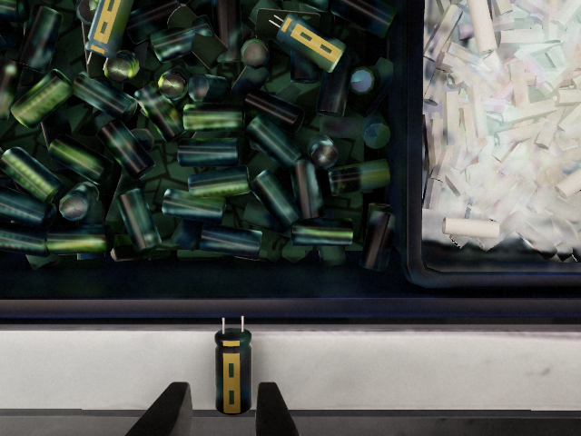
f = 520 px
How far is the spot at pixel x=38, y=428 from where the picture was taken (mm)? 206 millimeters
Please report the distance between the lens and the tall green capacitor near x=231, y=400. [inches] 5.1 inches
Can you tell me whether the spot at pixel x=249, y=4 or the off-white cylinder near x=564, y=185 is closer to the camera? the off-white cylinder near x=564, y=185
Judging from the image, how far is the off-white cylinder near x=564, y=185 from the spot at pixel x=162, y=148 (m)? 0.128 meters
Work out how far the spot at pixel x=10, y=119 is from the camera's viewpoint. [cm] 18.4 centimeters
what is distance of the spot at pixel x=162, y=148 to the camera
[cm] 18.5 centimeters
